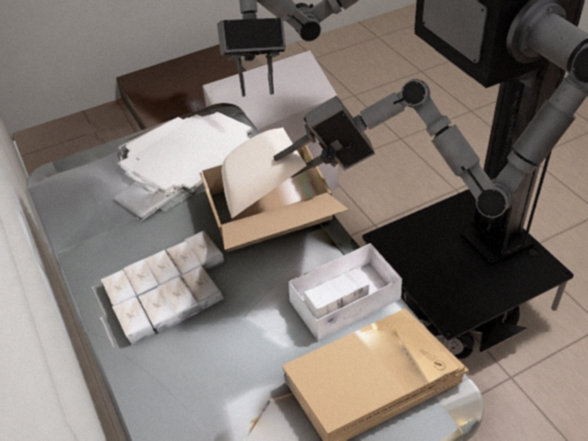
- Tell me the distance from the viewpoint to the puffy cream pouch seen at 242,177. Reply in plain English.
- Depth: 1.47 m.
- Camera-to-card seen at 200,245 range? Reply in plain English.
- It's roughly 1.51 m from the lens.
- I'd like to know which is nearer the camera: the spot at 503,417 or the white open box seen at 372,266. Reply in plain English.
- The white open box seen at 372,266 is nearer the lens.
- Tell me the distance from the camera to the spot at 366,328. Reply in plain English.
- Depth: 1.29 m.
- I need the actual distance from the card seen at 200,245 to the spot at 548,245, not the on-screen one. Reply in plain English.
- approx 1.71 m
- How far away from the viewer does the spot at 546,24 sit? Reply in plain English.
- I'd say 1.39 m.
- Which object lies further away from the lens, the spot at 548,245 or the spot at 266,172? Reply in plain English.
- The spot at 548,245, by depth.
